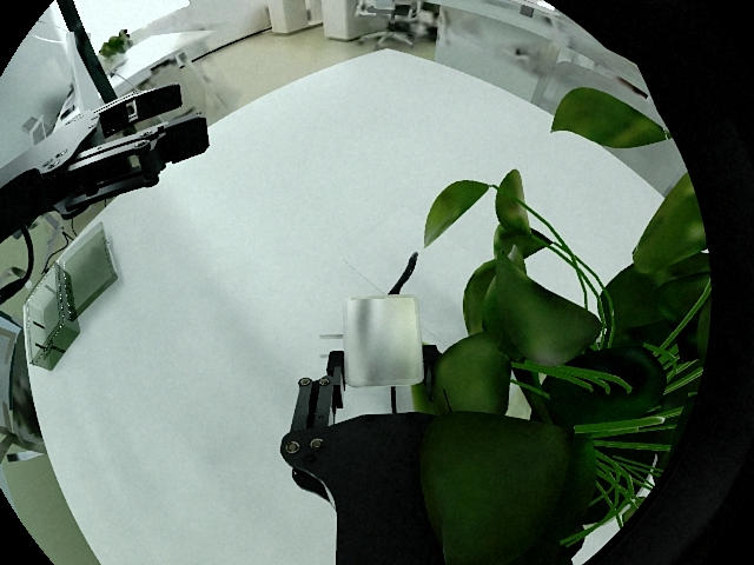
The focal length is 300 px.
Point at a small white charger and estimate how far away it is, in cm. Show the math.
Position in the image: (392, 324)
Edge pixels: (368, 295), (373, 387)
Size in the image = √((373 − 368)² + (387 − 295)²) = 92 px
Actual size ≈ 5.4 cm
Distance = focal length × actual size / size in the image = 300 × 5.4 / 92 = 17.6 cm
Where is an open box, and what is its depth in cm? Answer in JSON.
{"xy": [64, 285], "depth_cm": 29.0}
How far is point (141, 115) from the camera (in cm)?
12.2
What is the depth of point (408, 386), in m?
0.28
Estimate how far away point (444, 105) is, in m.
0.52
